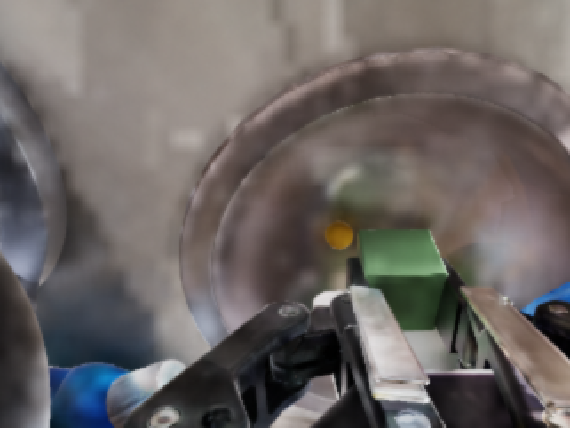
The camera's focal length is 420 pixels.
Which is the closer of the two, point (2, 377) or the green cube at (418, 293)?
point (2, 377)
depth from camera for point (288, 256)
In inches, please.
8.2 inches
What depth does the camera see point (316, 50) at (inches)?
4.7 inches
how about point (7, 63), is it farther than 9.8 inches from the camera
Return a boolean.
false
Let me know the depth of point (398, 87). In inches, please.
4.8 inches
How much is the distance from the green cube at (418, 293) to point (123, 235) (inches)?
4.1 inches
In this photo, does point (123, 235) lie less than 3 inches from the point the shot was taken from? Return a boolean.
false
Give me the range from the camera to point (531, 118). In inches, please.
4.9 inches
